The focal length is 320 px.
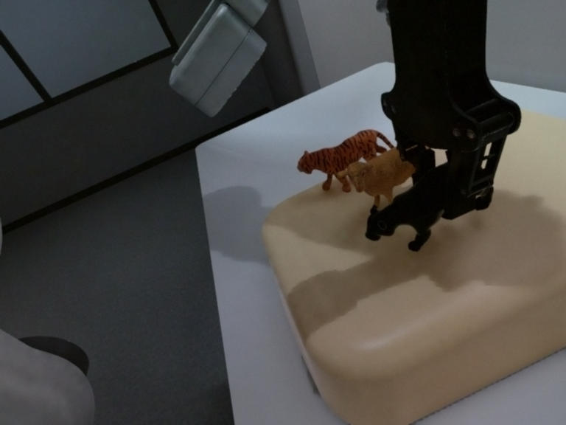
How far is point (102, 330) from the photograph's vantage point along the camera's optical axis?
1613 mm

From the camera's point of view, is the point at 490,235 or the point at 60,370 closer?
the point at 490,235

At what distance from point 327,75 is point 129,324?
1539 millimetres

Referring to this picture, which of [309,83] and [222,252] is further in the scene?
[309,83]

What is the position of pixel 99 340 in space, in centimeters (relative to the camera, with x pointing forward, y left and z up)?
(156.7, 89.3, -62.1)

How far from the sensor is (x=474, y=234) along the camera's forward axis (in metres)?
0.25

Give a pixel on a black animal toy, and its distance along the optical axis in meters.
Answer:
(419,202), 0.219 meters

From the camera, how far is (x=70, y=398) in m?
0.32

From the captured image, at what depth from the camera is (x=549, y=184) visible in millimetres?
260

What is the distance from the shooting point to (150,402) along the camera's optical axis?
1.21 metres

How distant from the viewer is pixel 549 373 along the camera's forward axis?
230 mm

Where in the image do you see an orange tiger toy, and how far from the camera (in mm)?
(350, 149), 324 mm

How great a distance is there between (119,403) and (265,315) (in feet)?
4.09

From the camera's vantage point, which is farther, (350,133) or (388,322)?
(350,133)

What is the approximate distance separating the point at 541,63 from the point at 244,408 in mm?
676

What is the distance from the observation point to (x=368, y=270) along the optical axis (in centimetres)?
25.3

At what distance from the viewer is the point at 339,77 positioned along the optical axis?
1402 mm

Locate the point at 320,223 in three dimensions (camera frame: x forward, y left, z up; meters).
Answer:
(0.319, -0.037, -0.011)

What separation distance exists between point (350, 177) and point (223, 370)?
1162 millimetres
